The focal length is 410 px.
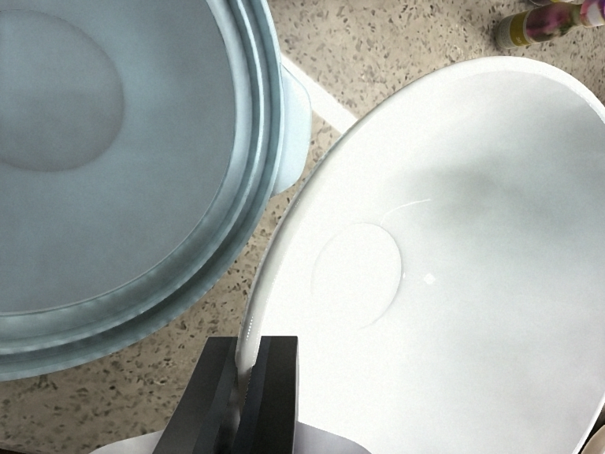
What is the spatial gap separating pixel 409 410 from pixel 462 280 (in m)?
0.050

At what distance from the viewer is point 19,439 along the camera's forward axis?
9.31 inches

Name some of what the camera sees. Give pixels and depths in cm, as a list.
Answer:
- tiny bottle [554, 13]: 27.0 cm

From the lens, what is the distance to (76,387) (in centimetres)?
24.3

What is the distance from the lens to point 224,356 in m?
0.071

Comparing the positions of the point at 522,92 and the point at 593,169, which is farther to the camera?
the point at 593,169

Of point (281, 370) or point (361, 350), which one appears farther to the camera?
point (361, 350)

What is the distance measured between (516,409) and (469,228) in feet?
0.202

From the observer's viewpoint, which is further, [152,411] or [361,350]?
[152,411]

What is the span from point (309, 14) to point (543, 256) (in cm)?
19.7

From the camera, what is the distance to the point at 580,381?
0.132 metres

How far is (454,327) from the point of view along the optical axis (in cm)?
15.2

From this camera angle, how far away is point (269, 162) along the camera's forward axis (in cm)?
16.7

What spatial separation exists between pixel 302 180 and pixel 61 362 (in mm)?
175

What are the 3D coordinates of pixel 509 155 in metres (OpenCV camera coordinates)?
(0.060, -0.021, 0.119)

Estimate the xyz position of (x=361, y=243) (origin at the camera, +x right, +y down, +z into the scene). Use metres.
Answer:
(0.021, 0.006, 0.144)

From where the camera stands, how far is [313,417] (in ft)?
0.390

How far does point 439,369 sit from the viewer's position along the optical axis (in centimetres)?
14.8
